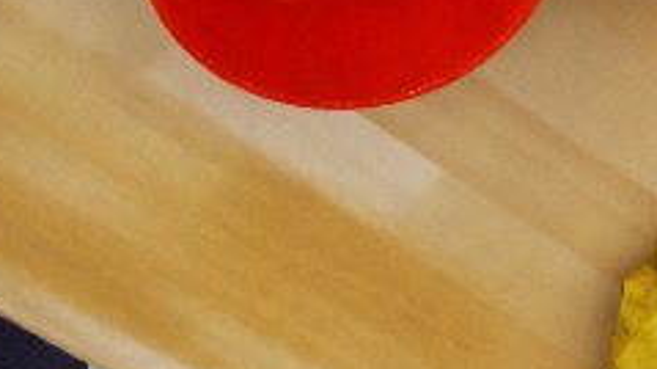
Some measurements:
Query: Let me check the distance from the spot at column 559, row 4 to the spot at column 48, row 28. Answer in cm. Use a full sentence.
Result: The distance of the spot at column 559, row 4 from the spot at column 48, row 28 is about 11.5 cm.
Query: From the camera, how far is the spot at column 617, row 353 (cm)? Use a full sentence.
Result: Along the camera's viewing axis, the spot at column 617, row 353 is 29.8 cm out.
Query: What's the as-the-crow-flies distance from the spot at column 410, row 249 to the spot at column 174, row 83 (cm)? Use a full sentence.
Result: The direct distance between the spot at column 410, row 249 and the spot at column 174, row 83 works out to 7.1 cm.
